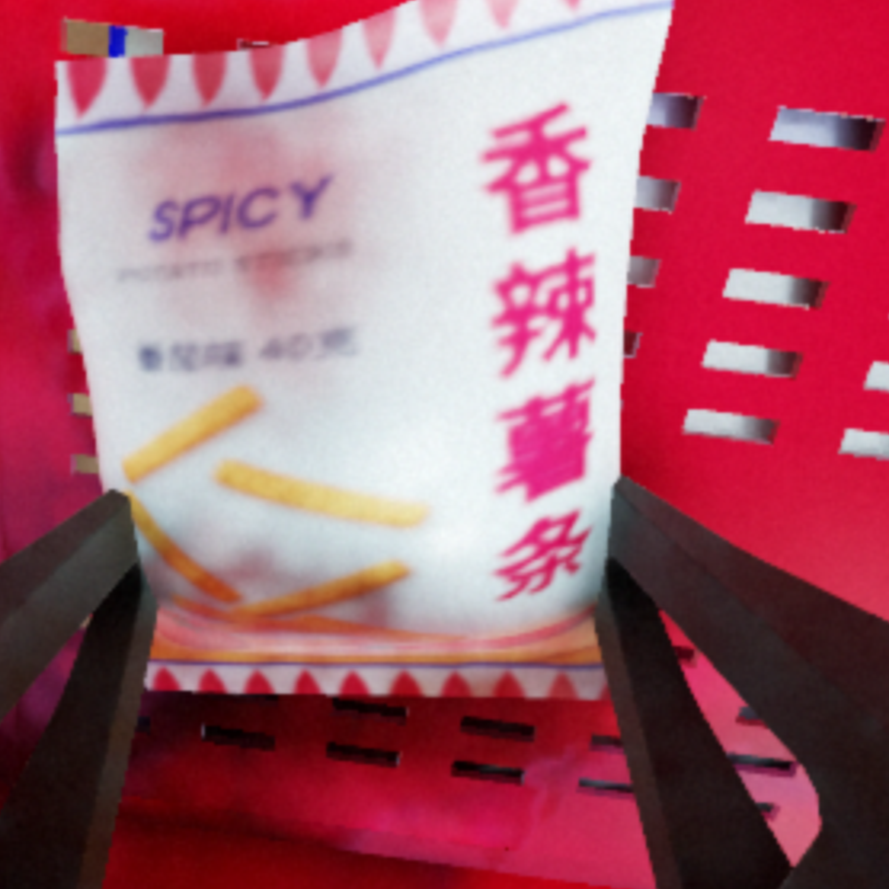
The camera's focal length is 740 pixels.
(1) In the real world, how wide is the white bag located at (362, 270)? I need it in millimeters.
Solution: 74 millimeters
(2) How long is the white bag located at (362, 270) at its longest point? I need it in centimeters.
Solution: 10.7 centimeters
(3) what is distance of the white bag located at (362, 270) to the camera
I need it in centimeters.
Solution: 9.2 centimeters
